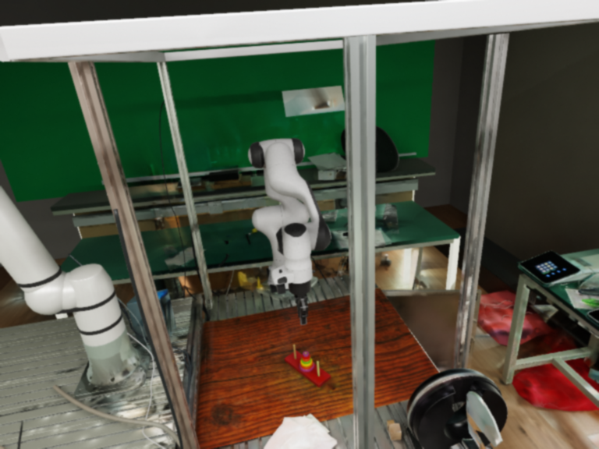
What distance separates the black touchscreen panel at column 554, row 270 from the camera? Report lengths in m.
roughly 1.80m

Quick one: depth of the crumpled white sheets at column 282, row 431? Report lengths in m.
roughly 1.13m

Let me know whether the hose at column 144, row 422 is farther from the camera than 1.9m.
no

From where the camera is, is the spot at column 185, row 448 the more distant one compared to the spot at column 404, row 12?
yes

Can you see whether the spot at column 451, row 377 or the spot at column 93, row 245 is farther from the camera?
the spot at column 93, row 245

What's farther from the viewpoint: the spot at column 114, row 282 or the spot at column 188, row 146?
the spot at column 188, row 146

